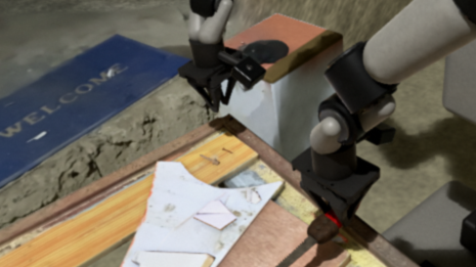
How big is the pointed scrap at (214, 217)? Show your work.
Actual span: about 4.4 cm
Endpoints: (207, 224), (227, 207)
Span in the image = sqrt((227 - 207)^2 + (224 - 207)^2) = 26 px
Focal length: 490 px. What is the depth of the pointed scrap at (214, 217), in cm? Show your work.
Depth = focal length * actual span / span in the image = 490 * 4.4 / 26 = 82.9 cm
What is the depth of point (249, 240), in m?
0.759
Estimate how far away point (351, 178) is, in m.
0.613
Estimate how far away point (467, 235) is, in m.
1.134
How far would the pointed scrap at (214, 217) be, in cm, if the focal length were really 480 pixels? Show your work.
Depth = focal length * actual span / span in the image = 480 * 4.4 / 26 = 81.2 cm
